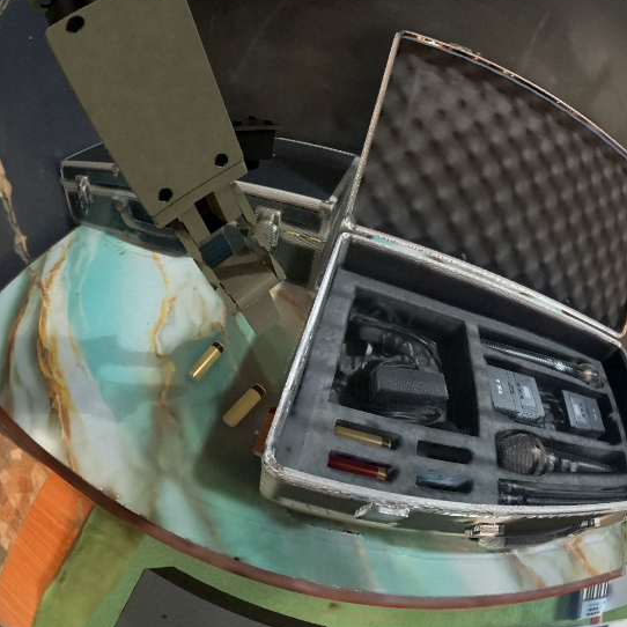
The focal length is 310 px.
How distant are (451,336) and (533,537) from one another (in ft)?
0.868

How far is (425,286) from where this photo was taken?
36.2cm

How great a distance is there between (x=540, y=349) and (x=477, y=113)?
1.065ft

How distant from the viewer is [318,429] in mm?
224

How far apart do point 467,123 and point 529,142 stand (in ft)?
0.296

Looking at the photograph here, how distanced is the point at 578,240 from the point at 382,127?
12.23 inches

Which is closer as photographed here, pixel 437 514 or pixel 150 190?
pixel 150 190

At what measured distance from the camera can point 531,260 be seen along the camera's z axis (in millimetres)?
329

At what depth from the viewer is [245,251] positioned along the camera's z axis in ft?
0.495

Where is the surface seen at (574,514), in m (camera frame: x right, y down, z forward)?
(0.208, 0.160, 0.143)

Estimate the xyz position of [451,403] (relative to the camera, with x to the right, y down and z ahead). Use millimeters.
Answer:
(159, 103, 318)

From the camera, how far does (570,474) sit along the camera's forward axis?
0.212 metres

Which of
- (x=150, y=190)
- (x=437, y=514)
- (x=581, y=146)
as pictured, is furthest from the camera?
(x=581, y=146)

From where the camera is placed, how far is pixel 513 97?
0.866 feet

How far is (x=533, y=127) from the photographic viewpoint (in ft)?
0.895

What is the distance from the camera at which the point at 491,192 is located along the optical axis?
31.3cm

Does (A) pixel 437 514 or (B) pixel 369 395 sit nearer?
(A) pixel 437 514
